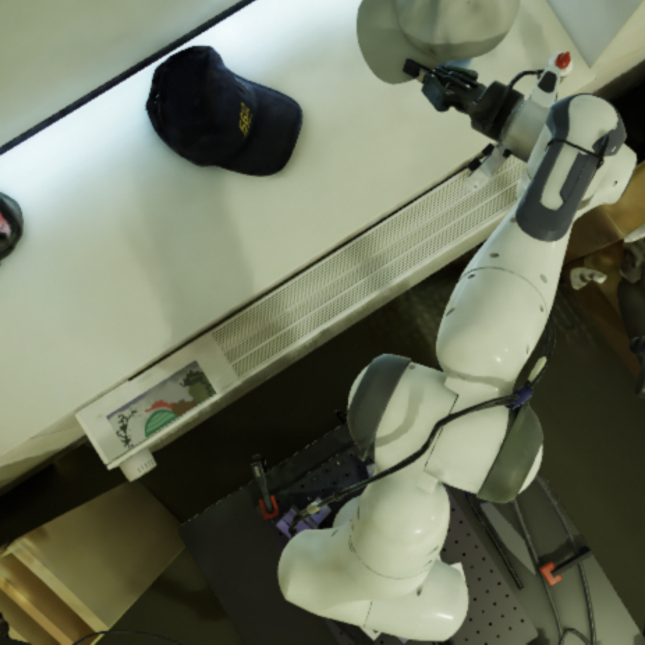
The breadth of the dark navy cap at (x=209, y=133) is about 0.2 m.
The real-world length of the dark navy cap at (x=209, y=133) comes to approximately 0.3 m.
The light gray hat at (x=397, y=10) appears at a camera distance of 1.3 m.
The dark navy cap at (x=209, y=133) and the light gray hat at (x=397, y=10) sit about 0.4 m from each other.
